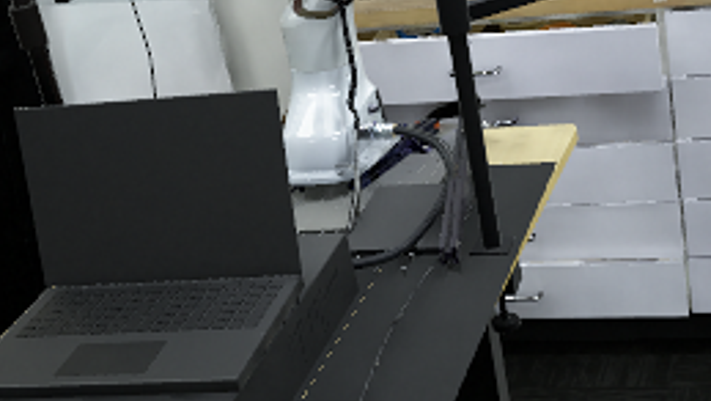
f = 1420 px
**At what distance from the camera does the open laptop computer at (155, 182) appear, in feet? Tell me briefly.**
Maybe 5.8 feet.

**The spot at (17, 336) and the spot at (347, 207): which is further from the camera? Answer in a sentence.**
I'd go with the spot at (347, 207).

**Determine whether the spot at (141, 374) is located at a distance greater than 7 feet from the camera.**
no

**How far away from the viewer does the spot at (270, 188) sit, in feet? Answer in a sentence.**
That's 5.6 feet.

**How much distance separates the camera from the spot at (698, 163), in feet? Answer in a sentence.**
It's 9.7 feet away.

